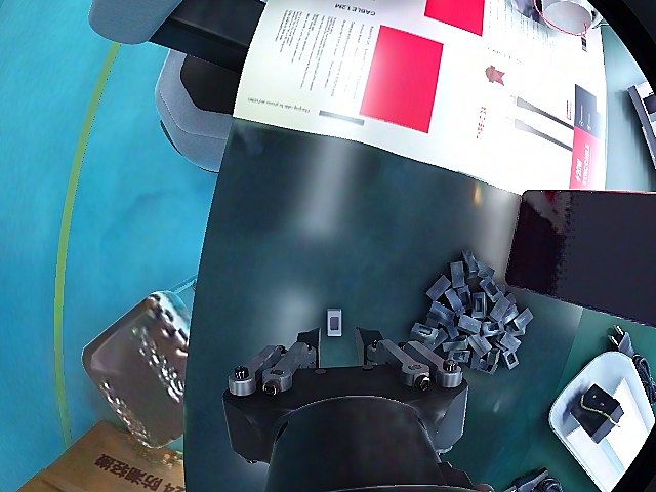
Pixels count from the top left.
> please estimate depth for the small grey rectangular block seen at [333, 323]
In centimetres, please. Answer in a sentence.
The camera sees the small grey rectangular block seen at [333, 323] at a depth of 25.0 centimeters.
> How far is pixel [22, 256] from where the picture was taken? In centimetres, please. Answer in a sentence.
Judging by eye, pixel [22, 256] is 98.8 centimeters from the camera.
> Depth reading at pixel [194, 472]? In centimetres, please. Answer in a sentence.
Pixel [194, 472] appears at a camera distance of 25.9 centimeters.
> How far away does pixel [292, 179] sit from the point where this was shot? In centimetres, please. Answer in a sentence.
Pixel [292, 179] lies at roughly 24.7 centimeters from the camera.
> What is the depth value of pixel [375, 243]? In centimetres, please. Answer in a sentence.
In this image, the depth of pixel [375, 243] is roughly 25.0 centimeters.
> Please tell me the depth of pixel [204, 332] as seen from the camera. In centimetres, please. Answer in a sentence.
The distance between the lens and pixel [204, 332] is 25.2 centimeters.
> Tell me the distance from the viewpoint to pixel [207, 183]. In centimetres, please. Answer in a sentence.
Pixel [207, 183] appears at a camera distance of 98.7 centimeters.
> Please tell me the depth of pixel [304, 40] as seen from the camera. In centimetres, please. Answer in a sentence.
The distance between the lens and pixel [304, 40] is 24.0 centimeters.
